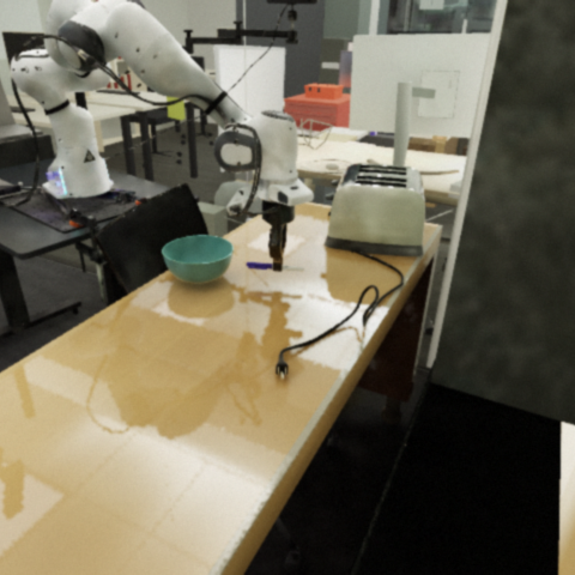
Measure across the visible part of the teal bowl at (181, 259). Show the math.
Physical size: about 15.4 cm
Opposite edges: (164, 258), (230, 258)
Size in pixels = 230 - 164 = 66 px
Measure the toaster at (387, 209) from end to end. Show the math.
Physical size: about 24.2 cm
Opposite edges: (332, 207), (425, 211)
Size in pixels = sqrt((425 - 332)^2 + (211 - 207)^2) = 93 px
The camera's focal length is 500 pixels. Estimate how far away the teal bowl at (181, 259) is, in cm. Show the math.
Distance = focal length * physical size / size in pixels = 500 * 15.4 / 66 = 116.7 cm
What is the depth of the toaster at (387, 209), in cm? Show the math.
Distance = focal length * physical size / size in pixels = 500 * 24.2 / 93 = 130.1 cm
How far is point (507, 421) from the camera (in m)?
1.954
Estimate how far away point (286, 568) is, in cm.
139.1
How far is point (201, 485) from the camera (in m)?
0.685
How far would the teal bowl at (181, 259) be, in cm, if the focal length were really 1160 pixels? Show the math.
Distance = focal length * physical size / size in pixels = 1160 * 15.4 / 66 = 270.7 cm
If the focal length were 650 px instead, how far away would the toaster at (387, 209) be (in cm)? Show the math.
Distance = focal length * physical size / size in pixels = 650 * 24.2 / 93 = 169.1 cm
